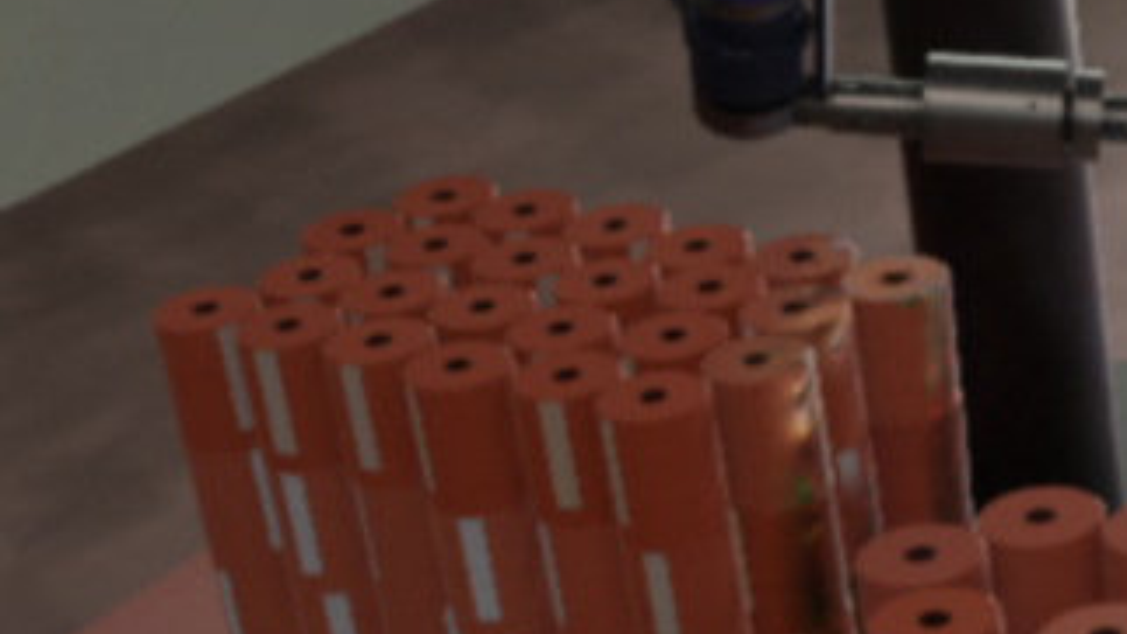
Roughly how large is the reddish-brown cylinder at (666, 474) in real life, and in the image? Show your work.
Physical size ≈ 12.5 cm
Edge pixels: (647, 371), (680, 549)
Apparent size = √((680 - 647)² + (549 - 371)²) = 181 px
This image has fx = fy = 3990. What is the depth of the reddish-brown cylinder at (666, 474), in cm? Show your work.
Depth = focal length × physical size / apparent size = 3990 × 12.5 / 181 = 275.6 cm
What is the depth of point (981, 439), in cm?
346.7
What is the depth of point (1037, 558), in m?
2.380
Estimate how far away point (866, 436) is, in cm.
287.5
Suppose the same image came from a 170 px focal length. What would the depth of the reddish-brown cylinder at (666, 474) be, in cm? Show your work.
Depth = focal length × physical size / apparent size = 170 × 12.5 / 181 = 11.7 cm
